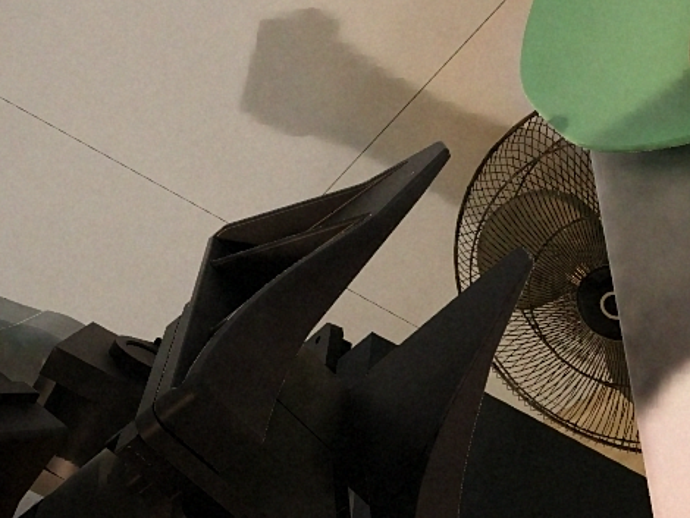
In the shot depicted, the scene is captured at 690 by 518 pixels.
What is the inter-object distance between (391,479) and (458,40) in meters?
0.891

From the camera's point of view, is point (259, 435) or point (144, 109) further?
point (144, 109)

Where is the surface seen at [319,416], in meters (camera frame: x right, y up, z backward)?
(-0.008, -0.048, -0.236)

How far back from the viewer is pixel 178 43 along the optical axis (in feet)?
3.534

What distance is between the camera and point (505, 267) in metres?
0.255

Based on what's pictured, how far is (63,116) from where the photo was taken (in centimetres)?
118.7

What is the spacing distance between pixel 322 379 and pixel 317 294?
67 millimetres

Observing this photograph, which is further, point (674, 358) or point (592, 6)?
point (592, 6)

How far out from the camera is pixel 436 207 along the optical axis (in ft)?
4.032

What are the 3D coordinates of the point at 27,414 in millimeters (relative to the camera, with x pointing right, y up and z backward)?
(-105, -52, -263)

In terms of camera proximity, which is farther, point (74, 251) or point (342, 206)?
point (74, 251)

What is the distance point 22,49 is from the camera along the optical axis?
1113 mm

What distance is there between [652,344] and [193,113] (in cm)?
98.6

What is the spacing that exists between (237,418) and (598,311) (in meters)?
0.831

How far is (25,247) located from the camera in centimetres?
139.9

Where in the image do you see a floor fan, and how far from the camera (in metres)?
(595, 314), 0.928 metres

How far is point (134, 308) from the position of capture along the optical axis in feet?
4.885

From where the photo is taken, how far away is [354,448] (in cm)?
24.2
